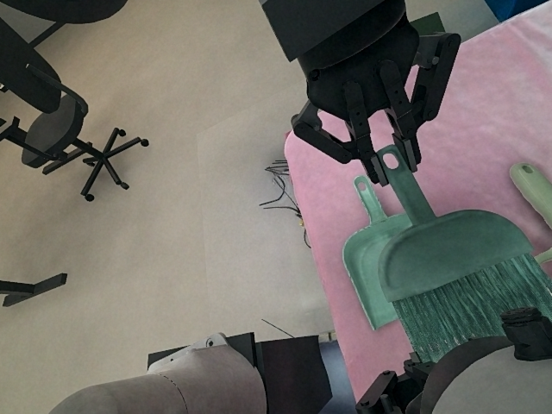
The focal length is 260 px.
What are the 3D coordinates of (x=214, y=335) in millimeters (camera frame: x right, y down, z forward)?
(-99, 206, 417)

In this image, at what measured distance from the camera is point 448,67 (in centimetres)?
18.8

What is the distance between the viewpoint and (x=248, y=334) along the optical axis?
1.312ft

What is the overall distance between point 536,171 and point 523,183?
0.022m

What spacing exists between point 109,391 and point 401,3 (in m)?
0.361

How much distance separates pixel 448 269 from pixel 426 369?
9.7 cm

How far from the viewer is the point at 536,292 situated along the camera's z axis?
204 mm

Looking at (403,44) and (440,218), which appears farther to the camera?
(440,218)

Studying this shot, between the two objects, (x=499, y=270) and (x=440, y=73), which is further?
(x=499, y=270)

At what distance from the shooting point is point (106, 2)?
0.504 ft

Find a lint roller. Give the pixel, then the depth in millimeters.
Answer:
[540,191], 306 millimeters

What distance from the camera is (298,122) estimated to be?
8.17 inches

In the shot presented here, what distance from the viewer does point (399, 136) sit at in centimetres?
22.6

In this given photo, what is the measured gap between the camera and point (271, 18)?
113mm

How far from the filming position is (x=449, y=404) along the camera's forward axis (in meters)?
0.069

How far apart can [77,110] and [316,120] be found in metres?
1.933

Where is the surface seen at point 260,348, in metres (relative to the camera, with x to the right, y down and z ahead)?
(-0.023, 0.217, 0.397)

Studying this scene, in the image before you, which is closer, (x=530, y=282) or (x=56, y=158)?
(x=530, y=282)
